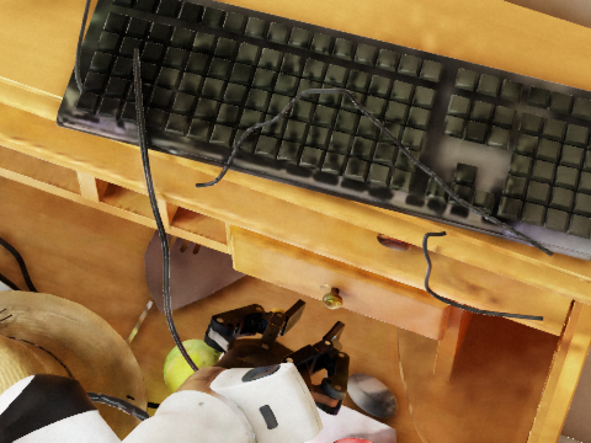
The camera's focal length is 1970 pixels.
**What is the distance between the camera and the surface at (91, 307)? Measure in metres. Number only.**
1.98

**Give me the depth of the surface at (144, 336). Measure in metres. Number only.**
1.97

**What is the direct line distance between the surface at (326, 356) and the surface at (463, 97)? Measure in metres. Number only.**
0.28

